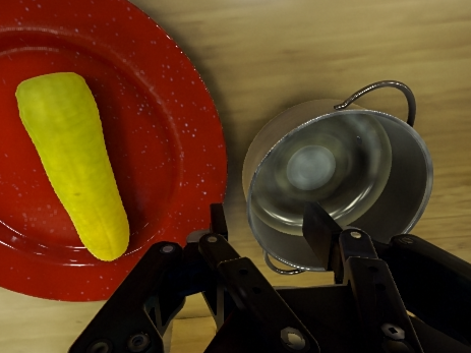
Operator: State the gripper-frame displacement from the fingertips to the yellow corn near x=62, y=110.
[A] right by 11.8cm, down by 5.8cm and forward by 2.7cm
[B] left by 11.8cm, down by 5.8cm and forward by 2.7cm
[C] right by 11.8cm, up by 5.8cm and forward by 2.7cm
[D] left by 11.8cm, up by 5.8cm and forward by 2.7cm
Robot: [D]
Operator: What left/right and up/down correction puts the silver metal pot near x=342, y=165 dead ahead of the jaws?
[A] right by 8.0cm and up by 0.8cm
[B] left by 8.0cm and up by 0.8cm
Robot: [A]
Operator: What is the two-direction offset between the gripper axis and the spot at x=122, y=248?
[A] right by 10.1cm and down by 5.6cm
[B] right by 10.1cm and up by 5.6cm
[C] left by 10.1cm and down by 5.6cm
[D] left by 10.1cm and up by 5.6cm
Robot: [C]
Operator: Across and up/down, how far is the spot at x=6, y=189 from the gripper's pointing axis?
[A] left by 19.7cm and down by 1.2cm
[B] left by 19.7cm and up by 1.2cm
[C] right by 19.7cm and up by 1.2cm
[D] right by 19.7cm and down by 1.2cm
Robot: [A]
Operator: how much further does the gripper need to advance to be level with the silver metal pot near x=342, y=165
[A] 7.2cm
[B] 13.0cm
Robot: [A]
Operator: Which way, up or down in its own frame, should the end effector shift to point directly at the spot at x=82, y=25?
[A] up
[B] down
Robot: [A]
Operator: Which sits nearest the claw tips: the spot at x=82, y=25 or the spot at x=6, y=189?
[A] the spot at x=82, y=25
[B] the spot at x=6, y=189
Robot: [A]
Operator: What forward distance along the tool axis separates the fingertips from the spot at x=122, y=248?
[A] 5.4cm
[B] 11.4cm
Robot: [A]
